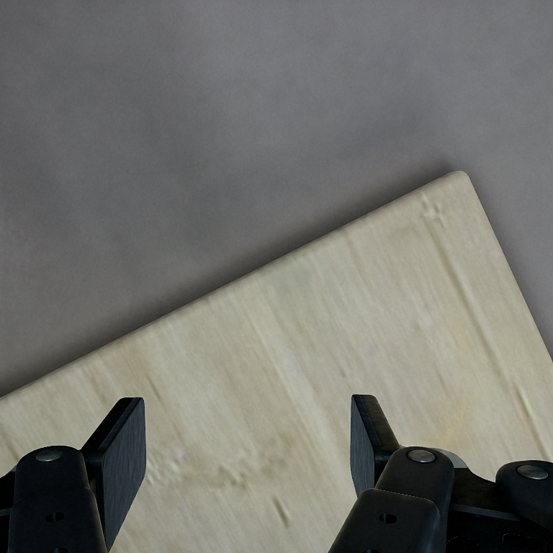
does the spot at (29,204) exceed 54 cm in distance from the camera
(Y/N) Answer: N.
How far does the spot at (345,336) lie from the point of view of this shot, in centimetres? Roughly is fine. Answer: Close to 24 cm.
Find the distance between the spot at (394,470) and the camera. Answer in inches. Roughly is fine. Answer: Roughly 4 in.
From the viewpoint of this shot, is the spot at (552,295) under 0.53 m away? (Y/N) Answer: Y.
